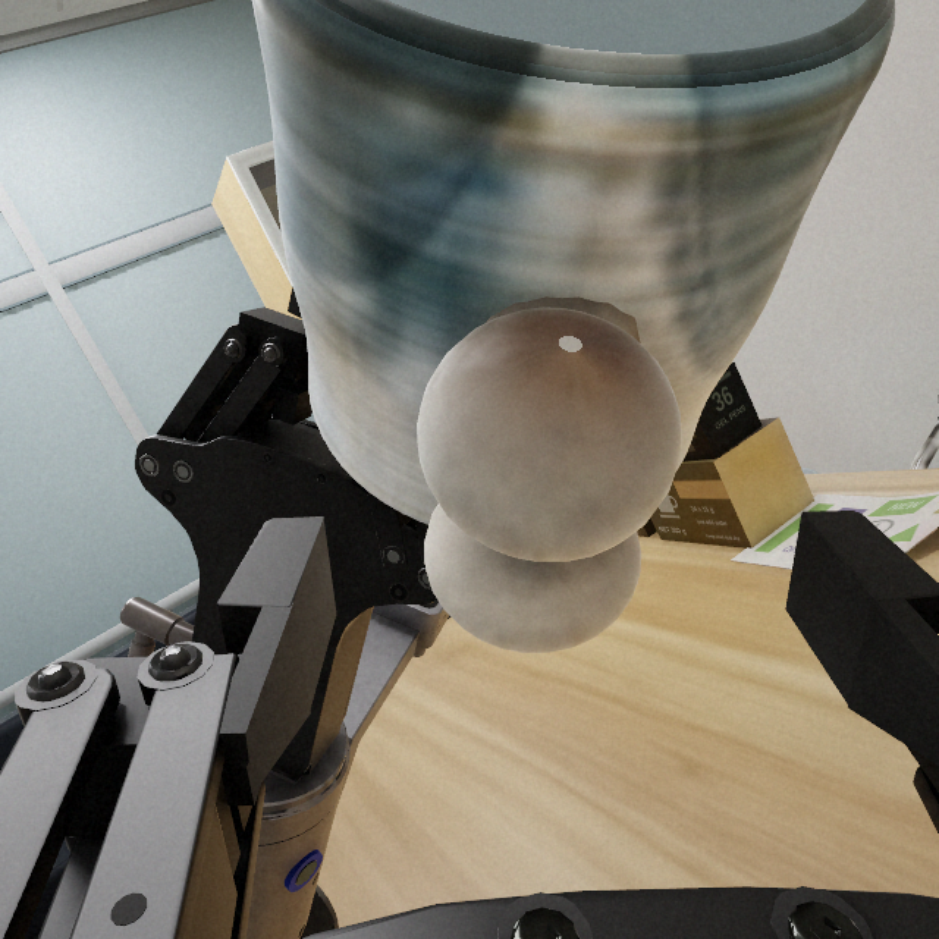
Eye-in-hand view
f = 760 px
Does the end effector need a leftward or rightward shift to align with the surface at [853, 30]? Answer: right
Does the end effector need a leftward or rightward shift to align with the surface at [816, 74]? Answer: right
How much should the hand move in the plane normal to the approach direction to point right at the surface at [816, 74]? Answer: right: 2.7 cm, up: 5.8 cm
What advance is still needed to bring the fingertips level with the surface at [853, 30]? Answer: 1.9 cm
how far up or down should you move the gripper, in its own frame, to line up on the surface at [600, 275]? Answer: up: 3.5 cm
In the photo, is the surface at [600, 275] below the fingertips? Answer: no
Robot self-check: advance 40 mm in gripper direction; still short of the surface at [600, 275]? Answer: no
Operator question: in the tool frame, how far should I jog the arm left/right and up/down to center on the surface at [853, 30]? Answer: right: 3.3 cm, up: 6.3 cm
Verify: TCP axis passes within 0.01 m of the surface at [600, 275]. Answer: no
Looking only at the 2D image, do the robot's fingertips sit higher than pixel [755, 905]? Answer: yes
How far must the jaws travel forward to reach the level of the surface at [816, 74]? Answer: 1.3 cm
